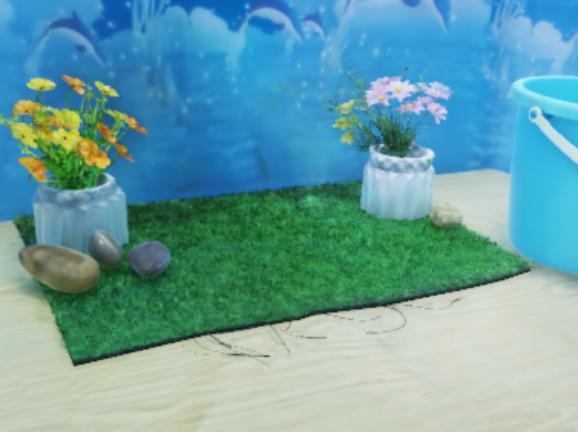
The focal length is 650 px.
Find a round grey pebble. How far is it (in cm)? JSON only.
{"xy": [109, 253], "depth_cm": 62.2}
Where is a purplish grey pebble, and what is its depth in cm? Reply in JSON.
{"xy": [143, 261], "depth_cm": 61.7}
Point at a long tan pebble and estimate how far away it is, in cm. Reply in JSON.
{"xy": [40, 259], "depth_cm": 58.2}
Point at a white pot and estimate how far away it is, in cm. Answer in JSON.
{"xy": [98, 201], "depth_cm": 65.0}
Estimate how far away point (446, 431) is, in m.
0.460
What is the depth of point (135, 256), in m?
0.627
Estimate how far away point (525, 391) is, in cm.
50.8
